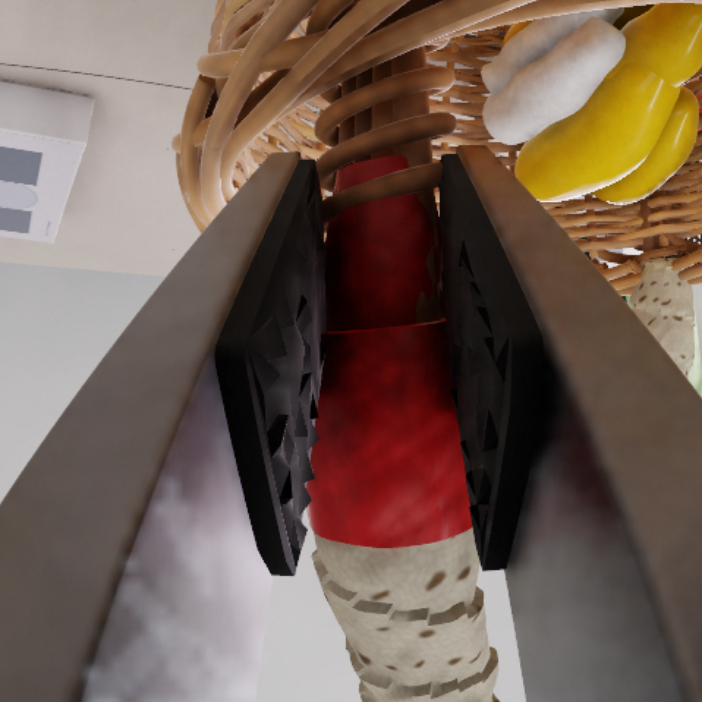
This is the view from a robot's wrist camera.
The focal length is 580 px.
Can you see if the white box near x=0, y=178 is left of the fingertips? True or false? -> true
Along the approach vector, what's the offset from the TCP to the white box? -> 211 mm
